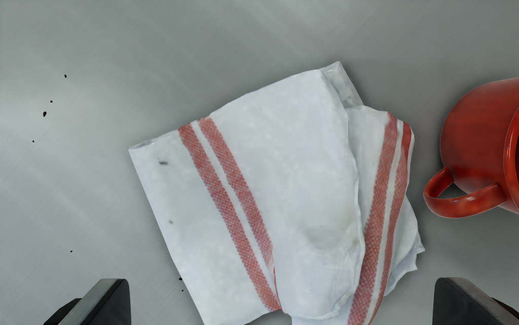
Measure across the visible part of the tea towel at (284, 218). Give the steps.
True span ≈ 16.1 cm
Endpoints: (174, 263), (409, 167)
Span in pixels = √((409 − 174)² + (263 − 167)²) = 254 px
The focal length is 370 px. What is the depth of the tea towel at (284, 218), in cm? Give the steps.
Distance from the camera = focal length × true span ÷ span in pixels = 370 × 16.1 ÷ 254 = 23.5 cm
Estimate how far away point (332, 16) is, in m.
0.244
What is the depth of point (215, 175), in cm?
23.5
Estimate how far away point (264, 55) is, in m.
0.247
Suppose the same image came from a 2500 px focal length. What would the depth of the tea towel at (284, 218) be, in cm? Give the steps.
Distance from the camera = focal length × true span ÷ span in pixels = 2500 × 16.1 ÷ 254 = 158.5 cm
